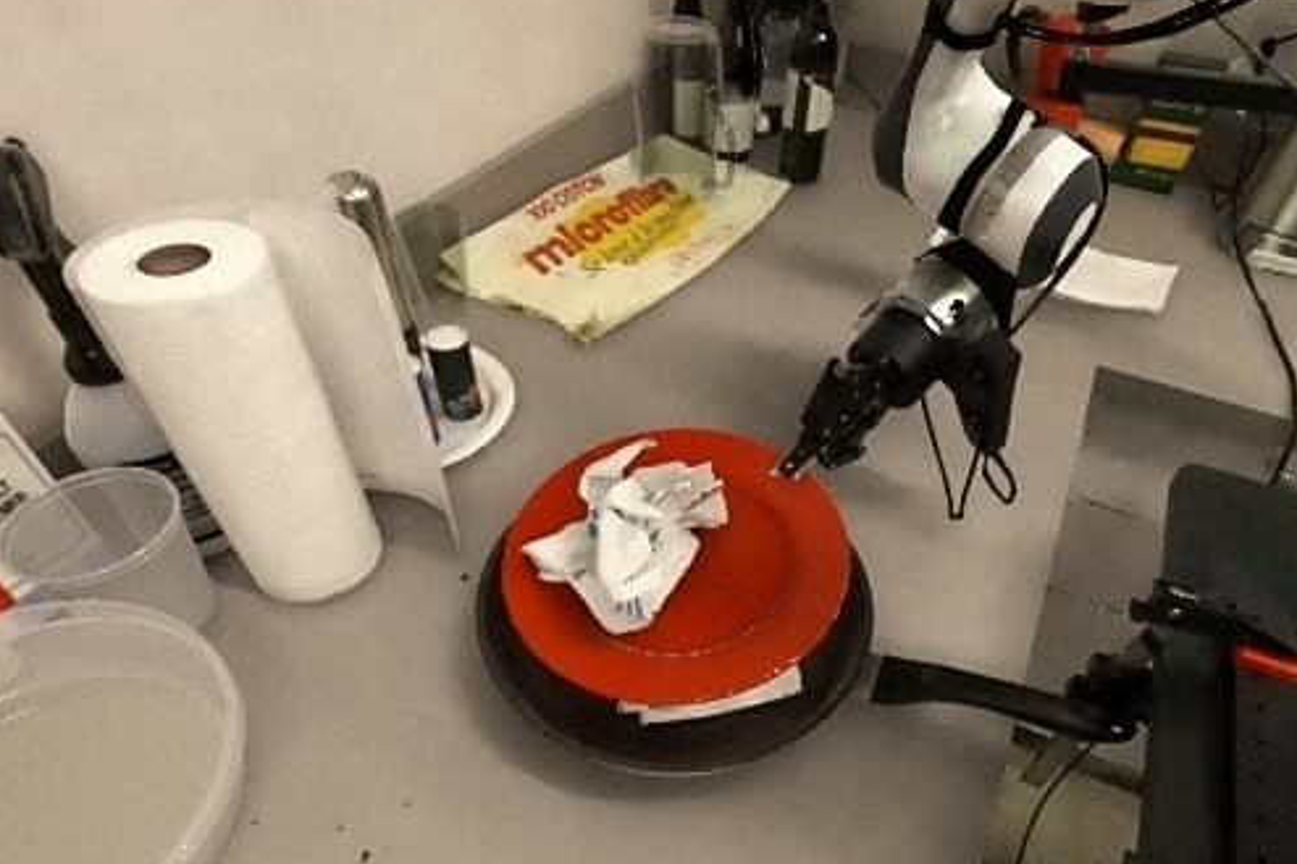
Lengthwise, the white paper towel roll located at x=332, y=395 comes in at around 0.302 m.
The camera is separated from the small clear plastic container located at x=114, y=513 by 0.622 m.
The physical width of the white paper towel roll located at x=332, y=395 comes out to 0.175 m.
